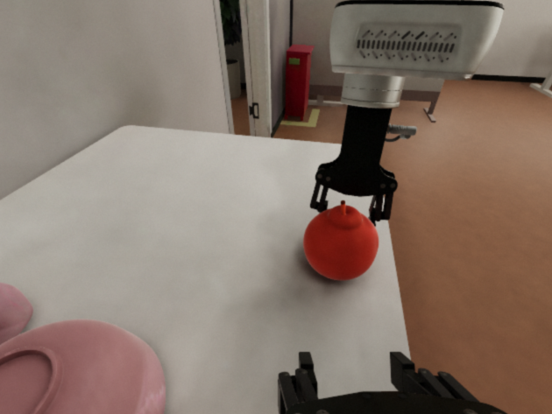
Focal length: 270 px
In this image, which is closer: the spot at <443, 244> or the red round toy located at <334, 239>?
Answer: The red round toy located at <334, 239>
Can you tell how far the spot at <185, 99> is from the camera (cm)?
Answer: Approximately 92 cm
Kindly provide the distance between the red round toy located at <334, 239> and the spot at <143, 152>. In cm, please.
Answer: Approximately 45 cm
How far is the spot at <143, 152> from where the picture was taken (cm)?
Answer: Approximately 55 cm
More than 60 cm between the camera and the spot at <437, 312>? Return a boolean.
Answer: True
